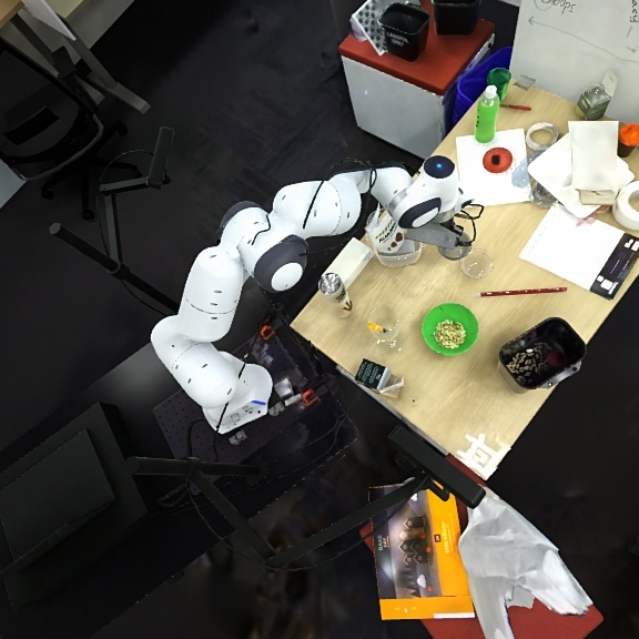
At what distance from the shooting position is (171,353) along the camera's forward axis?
1.03m

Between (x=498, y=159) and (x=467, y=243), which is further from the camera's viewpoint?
(x=498, y=159)

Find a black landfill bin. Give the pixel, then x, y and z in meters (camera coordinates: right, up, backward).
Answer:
(571, 343), at (0.644, -0.061, -1.187)

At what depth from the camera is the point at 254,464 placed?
1.35 metres

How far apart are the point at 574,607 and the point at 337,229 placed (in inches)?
37.51

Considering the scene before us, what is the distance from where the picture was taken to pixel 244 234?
35.17 inches

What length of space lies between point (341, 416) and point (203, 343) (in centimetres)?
49.0

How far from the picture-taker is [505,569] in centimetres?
112.6

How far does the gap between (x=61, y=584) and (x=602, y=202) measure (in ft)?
6.21

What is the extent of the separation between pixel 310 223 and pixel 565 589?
38.67 inches

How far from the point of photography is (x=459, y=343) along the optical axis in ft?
4.45

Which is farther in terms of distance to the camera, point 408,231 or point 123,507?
point 123,507

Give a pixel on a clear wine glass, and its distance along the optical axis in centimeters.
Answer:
(378, 315), 129.4 centimeters

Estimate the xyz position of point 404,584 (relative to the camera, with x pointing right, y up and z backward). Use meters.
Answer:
(0.240, -0.750, -1.330)

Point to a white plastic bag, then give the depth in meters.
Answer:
[494,555], 1.165 meters

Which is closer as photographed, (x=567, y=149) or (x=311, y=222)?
(x=311, y=222)

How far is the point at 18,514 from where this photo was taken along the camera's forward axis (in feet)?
4.50

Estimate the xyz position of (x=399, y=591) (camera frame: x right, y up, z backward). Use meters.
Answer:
(0.227, -0.769, -1.327)

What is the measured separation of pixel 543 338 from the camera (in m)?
1.30

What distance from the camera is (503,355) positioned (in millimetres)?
1255
